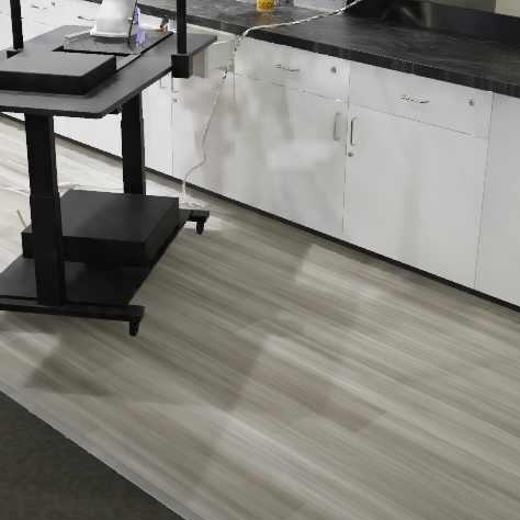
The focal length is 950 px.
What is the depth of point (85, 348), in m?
2.96
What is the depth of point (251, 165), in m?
3.91
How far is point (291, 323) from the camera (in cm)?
317.3
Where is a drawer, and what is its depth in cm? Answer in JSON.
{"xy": [326, 78], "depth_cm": 353.1}
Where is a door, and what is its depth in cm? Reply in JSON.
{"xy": [300, 140], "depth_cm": 369.9}
